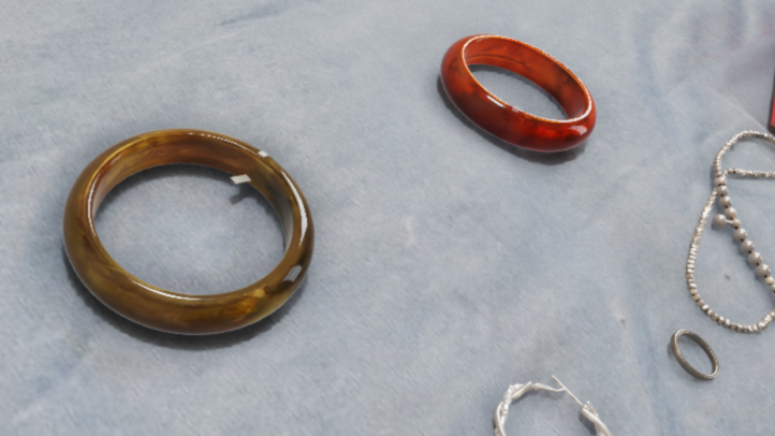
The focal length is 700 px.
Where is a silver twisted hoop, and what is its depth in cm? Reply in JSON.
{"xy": [499, 419], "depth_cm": 20.7}
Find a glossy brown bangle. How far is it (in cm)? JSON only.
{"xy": [147, 308], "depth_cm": 19.0}
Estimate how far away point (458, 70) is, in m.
0.31
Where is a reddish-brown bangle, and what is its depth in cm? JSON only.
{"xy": [499, 112], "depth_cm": 30.0}
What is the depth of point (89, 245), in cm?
19.6
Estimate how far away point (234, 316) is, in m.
0.20
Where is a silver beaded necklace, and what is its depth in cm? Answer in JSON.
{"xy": [761, 327], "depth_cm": 27.5}
